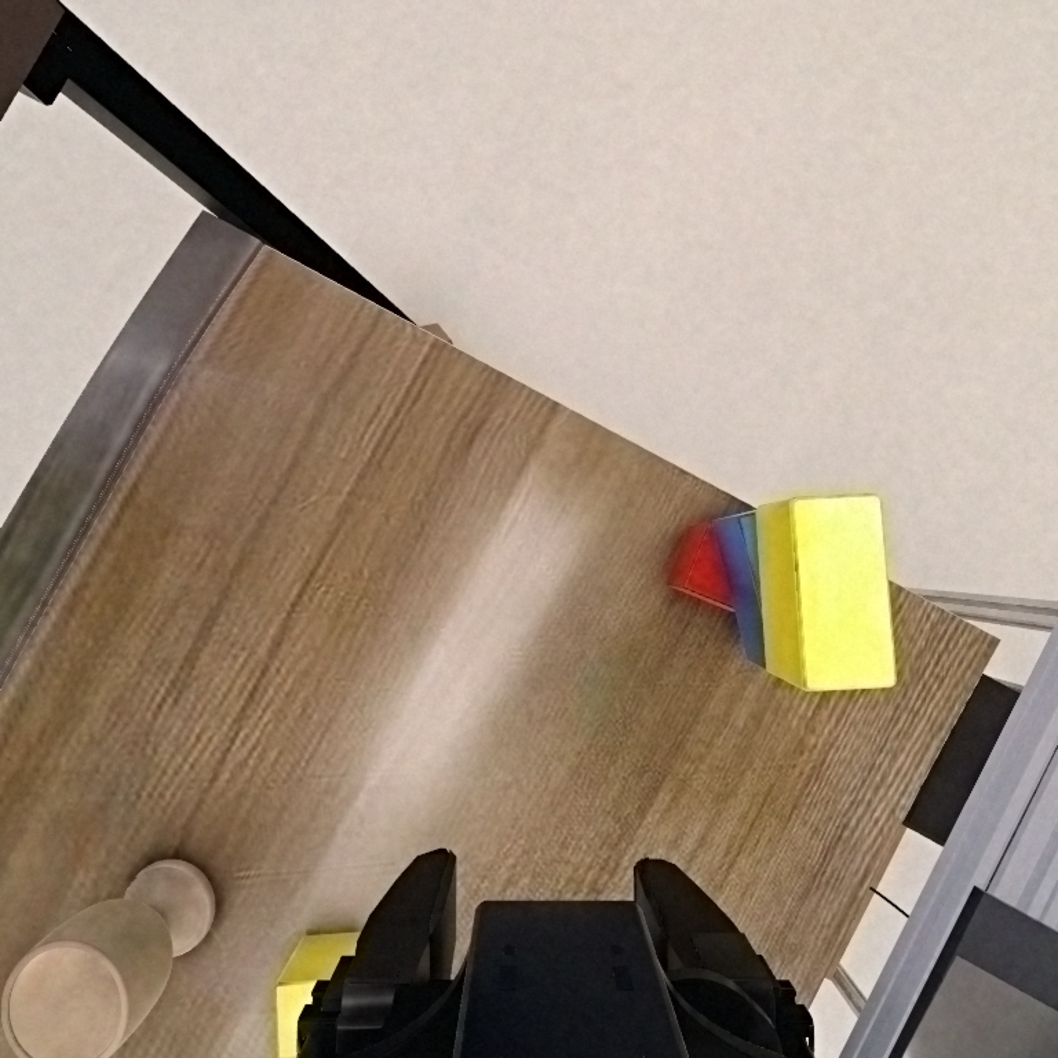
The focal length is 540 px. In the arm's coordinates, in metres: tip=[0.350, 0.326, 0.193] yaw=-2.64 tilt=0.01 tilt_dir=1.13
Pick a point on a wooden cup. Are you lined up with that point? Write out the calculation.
Wooden cup: at (59, 1009)
Spot straight below the gripper: (540, 757)
Offset right in the image ≈ -0.187 m
Offset up in the image ≈ -0.080 m
Image right, in the arm's axes = (cos(yaw), sin(yaw)) = (cos(-2.64), sin(-2.64)) = (-0.877, -0.481)
Image up, in the arm's axes = (-sin(yaw), cos(yaw)) = (0.481, -0.877)
Move = offset right × image right + offset up × image up = -0.187 × (-0.877, -0.481) + (-0.080) × (0.481, -0.877) = (0.126, 0.160) m
New position = tip + move = (0.350, 0.326) + (0.126, 0.160) = (0.476, 0.486) m
Length of the move = √(0.126² + 0.160²) = 0.204 m
Lined up (within 0.02 m)? 0.204 ≥ 0.02, so no
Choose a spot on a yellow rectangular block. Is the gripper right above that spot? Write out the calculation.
Yellow rectangular block: at (823, 540)
Spot straight below the gripper: (540, 757)
Offset right in the image ≈ 0.088 m
Offset up in the image ≈ 0.101 m
Image right, in the arm's axes = (cos(yaw), sin(yaw)) = (cos(-2.64), sin(-2.64)) = (-0.877, -0.481)
Image up, in the arm's axes = (-sin(yaw), cos(yaw)) = (0.481, -0.877)
Move = offset right × image right + offset up × image up = 0.088 × (-0.877, -0.481) + 0.101 × (0.481, -0.877) = (-0.029, -0.131) m
New position = tip + move = (0.350, 0.326) + (-0.029, -0.131) = (0.321, 0.195) m
Length of the move = √((-0.029)² + (-0.131)²) = 0.134 m
Lined up (within 0.02 m)? 0.134 ≥ 0.02, so no
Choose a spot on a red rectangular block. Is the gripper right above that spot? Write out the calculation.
Red rectangular block: at (703, 558)
Spot straight below the gripper: (540, 757)
Offset right in the image ≈ 0.069 m
Offset up in the image ≈ 0.094 m
Image right, in the arm's axes = (cos(yaw), sin(yaw)) = (cos(-2.64), sin(-2.64)) = (-0.877, -0.481)
Image up, in the arm's axes = (-sin(yaw), cos(yaw)) = (0.481, -0.877)
Move = offset right × image right + offset up × image up = 0.069 × (-0.877, -0.481) + 0.094 × (0.481, -0.877) = (-0.015, -0.116) m
New position = tip + move = (0.350, 0.326) + (-0.015, -0.116) = (0.335, 0.210) m
Length of the move = √((-0.015)² + (-0.116)²) = 0.117 m
Lined up (within 0.02 m)? 0.117 ≥ 0.02, so no
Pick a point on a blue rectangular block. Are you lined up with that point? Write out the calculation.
Blue rectangular block: at (747, 605)
Spot straight below the gripper: (540, 757)
Offset right in the image ≈ 0.081 m
Offset up in the image ≈ 0.077 m
Image right, in the arm's axes = (cos(yaw), sin(yaw)) = (cos(-2.64), sin(-2.64)) = (-0.877, -0.481)
Image up, in the arm's axes = (-sin(yaw), cos(yaw)) = (0.481, -0.877)
Move = offset right × image right + offset up × image up = 0.081 × (-0.877, -0.481) + 0.077 × (0.481, -0.877) = (-0.034, -0.106) m
New position = tip + move = (0.350, 0.326) + (-0.034, -0.106) = (0.316, 0.220) m
Length of the move = √((-0.034)² + (-0.106)²) = 0.111 m
Lined up (within 0.02 m)? 0.111 ≥ 0.02, so no
